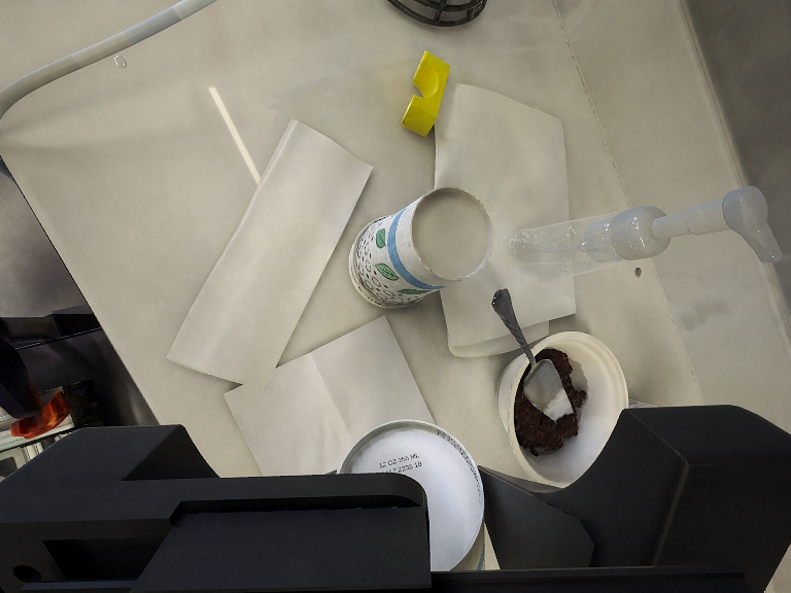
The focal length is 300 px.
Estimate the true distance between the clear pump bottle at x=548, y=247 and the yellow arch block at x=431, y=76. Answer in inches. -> The distance from the clear pump bottle at x=548, y=247 to the yellow arch block at x=431, y=76 is 8.2 in.
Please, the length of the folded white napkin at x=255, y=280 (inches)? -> The span of the folded white napkin at x=255, y=280 along its longest direction is 9.2 in.
